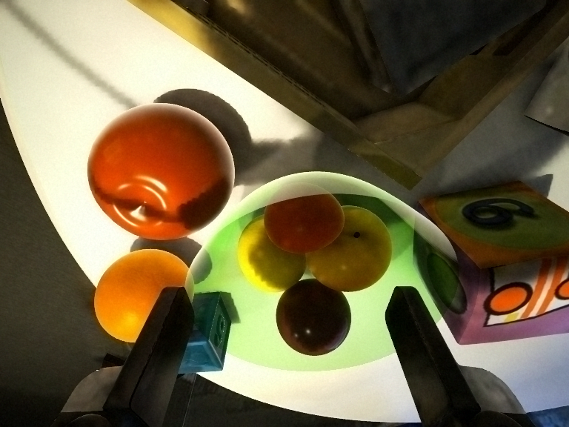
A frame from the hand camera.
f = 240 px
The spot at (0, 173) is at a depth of 132 cm.
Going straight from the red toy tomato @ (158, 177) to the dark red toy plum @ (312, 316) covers 12 cm.
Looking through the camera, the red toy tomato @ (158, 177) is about 11 cm away.
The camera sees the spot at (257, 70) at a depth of 10 cm.
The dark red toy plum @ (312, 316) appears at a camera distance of 16 cm.
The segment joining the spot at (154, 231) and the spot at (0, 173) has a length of 191 cm.
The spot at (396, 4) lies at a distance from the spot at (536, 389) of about 61 cm.
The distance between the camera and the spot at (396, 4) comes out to 9 cm.
